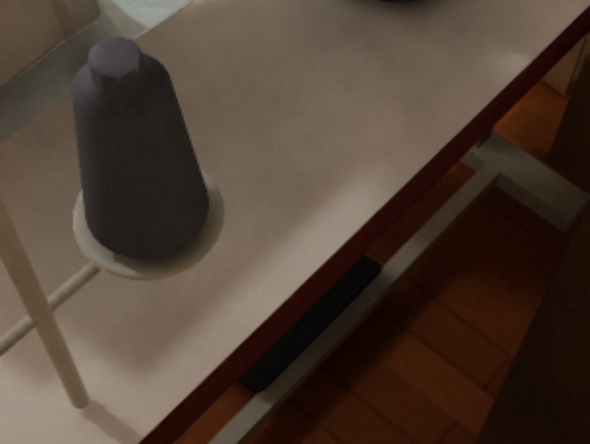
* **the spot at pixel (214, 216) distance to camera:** 55.2 centimeters
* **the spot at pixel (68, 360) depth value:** 57.0 centimeters
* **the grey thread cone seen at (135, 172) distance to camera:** 47.7 centimeters
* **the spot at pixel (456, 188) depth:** 167.4 centimeters
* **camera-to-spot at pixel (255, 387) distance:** 138.2 centimeters
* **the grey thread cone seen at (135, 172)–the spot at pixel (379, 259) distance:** 114.4 centimeters
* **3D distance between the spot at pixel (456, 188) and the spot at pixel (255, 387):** 52.9 centimeters
